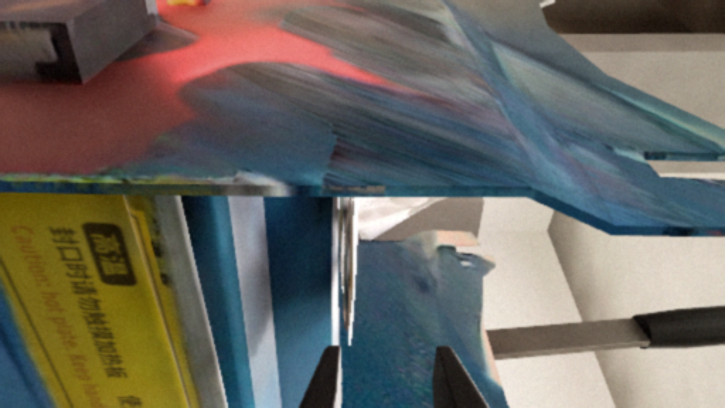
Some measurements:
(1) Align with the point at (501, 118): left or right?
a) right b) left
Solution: a
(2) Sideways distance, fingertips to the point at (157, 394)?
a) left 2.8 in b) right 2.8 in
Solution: a
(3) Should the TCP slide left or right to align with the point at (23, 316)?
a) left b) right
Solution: a
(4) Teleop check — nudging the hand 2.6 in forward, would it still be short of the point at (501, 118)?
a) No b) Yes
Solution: a
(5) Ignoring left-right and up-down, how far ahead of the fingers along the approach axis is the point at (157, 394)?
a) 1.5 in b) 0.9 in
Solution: b
